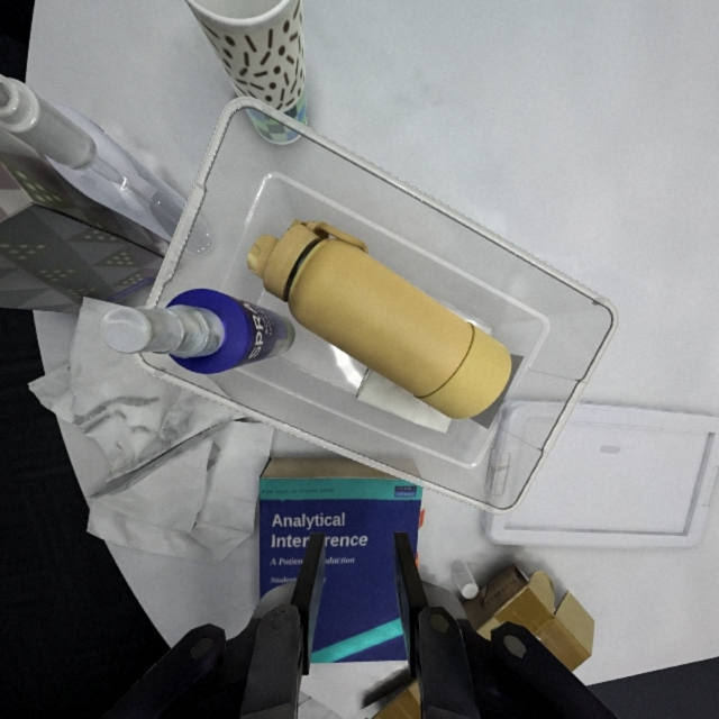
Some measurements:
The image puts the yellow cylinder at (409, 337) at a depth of 19.3 centimetres.
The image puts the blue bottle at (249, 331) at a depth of 14.1 centimetres.
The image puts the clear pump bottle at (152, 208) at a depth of 18.1 centimetres.
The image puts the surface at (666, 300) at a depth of 31.0 centimetres.
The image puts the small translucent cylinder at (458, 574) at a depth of 31.0 centimetres.
